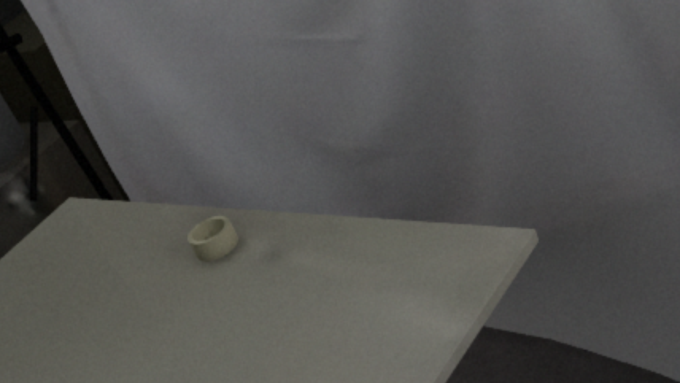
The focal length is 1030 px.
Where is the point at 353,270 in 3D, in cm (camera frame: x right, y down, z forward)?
(2.4, 14.0, 181.8)

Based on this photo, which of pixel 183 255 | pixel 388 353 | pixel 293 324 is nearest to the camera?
pixel 388 353

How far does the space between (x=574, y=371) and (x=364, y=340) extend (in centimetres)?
94.9

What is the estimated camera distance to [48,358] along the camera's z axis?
6.390ft

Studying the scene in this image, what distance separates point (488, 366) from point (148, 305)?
3.120 feet

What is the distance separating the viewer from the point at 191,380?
5.641 feet

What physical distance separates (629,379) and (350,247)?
0.842 meters

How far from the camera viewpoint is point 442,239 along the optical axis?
1.801m

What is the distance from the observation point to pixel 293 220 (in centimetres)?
204.7

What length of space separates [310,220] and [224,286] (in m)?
0.221

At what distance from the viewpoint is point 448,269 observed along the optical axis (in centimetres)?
172.0

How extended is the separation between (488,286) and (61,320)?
90.5 centimetres

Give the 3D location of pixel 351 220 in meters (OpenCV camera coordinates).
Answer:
(0.022, 0.055, 1.965)

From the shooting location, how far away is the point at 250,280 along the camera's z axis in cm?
191.7

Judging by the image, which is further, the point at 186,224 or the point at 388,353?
the point at 186,224

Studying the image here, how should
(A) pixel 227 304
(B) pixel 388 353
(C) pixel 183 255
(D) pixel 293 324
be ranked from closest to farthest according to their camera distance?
(B) pixel 388 353 → (D) pixel 293 324 → (A) pixel 227 304 → (C) pixel 183 255

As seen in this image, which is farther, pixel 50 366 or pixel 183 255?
pixel 183 255

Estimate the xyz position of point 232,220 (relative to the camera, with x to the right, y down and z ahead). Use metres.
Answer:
(-0.223, 0.060, 2.139)

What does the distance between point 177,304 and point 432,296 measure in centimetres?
53.4

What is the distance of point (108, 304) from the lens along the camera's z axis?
2036 millimetres

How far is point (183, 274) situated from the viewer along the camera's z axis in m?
2.027

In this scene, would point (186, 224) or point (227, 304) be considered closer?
point (227, 304)

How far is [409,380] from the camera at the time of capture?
4.996ft
